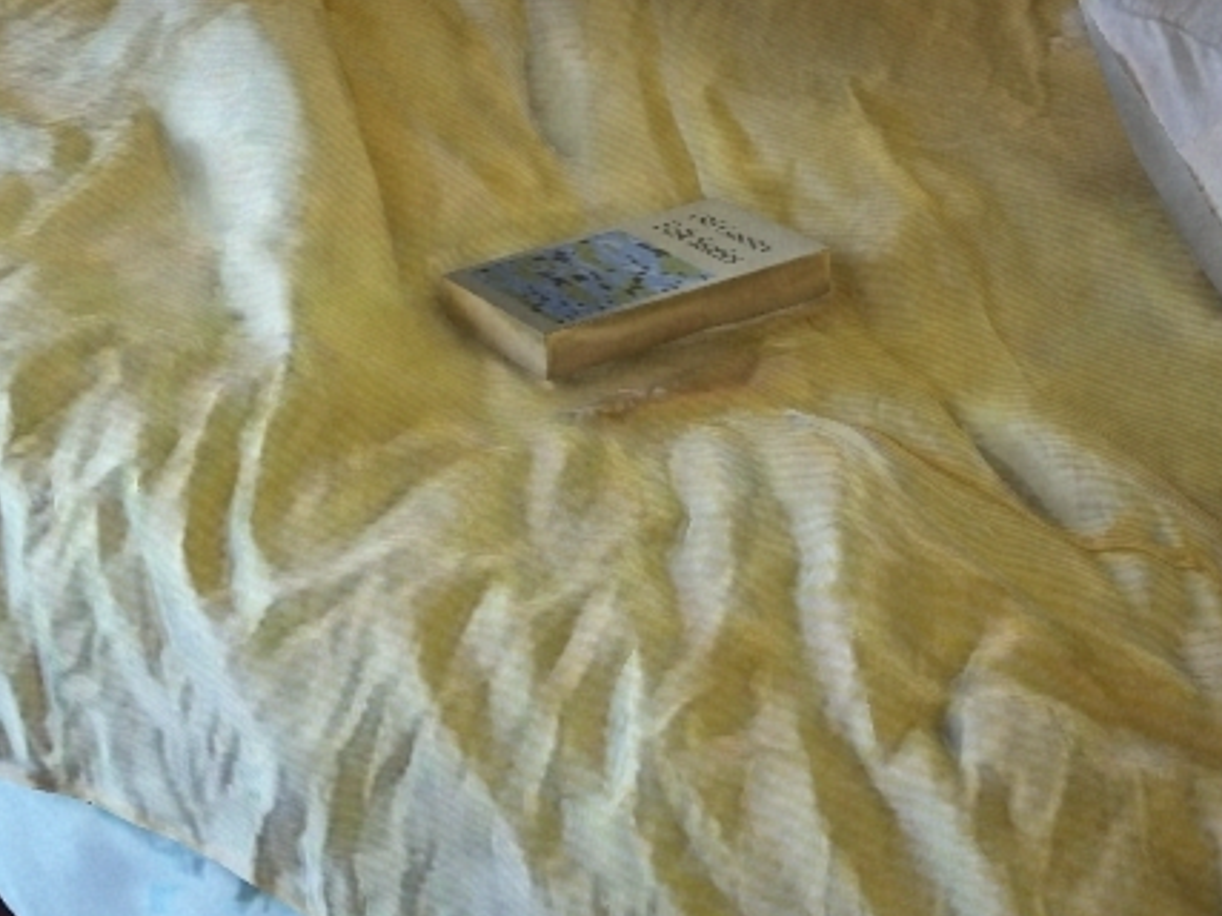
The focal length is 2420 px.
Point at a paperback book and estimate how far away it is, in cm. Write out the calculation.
Location: (691, 284)
Endpoints: (469, 334), (809, 237)
Apparent size = sqrt((809 - 469)^2 + (334 - 237)^2) = 354 px
True size: about 21.3 cm
Distance from the camera = focal length * true size / apparent size = 2420 * 21.3 / 354 = 145.6 cm
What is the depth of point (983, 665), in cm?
110.1
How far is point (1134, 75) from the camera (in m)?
1.461
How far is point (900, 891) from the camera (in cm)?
106.6
